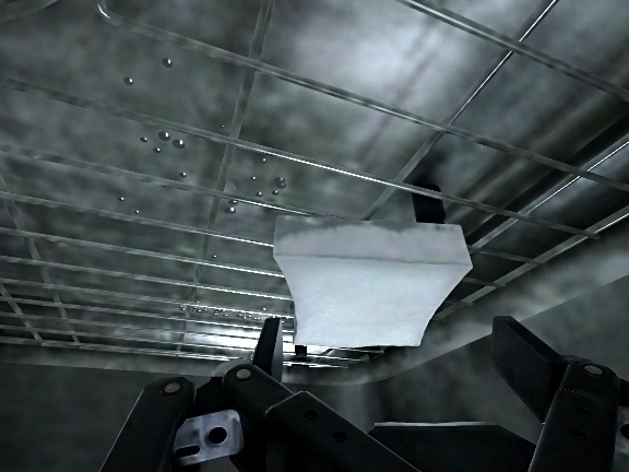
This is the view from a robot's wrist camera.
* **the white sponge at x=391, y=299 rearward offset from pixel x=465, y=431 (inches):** 3.1
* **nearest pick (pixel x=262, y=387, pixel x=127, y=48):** pixel x=262, y=387
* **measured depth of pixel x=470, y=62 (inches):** 5.0
